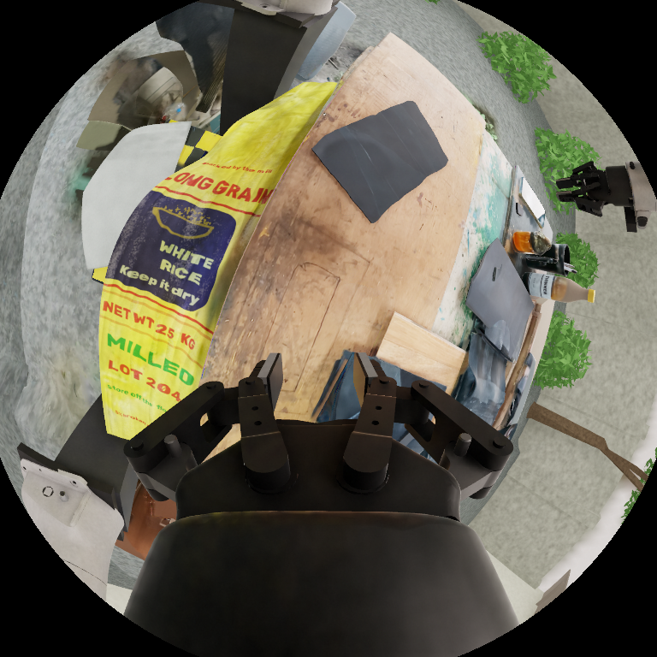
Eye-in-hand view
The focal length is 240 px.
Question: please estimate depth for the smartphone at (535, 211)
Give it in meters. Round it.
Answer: 0.45 meters

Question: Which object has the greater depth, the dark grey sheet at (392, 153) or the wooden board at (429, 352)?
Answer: the wooden board

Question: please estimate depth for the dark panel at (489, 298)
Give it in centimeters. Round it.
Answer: 41 centimeters

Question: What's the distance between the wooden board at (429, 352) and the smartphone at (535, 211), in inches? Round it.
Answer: 22 inches

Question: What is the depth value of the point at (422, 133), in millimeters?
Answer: 287 millimeters

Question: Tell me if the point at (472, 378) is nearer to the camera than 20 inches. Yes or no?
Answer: yes

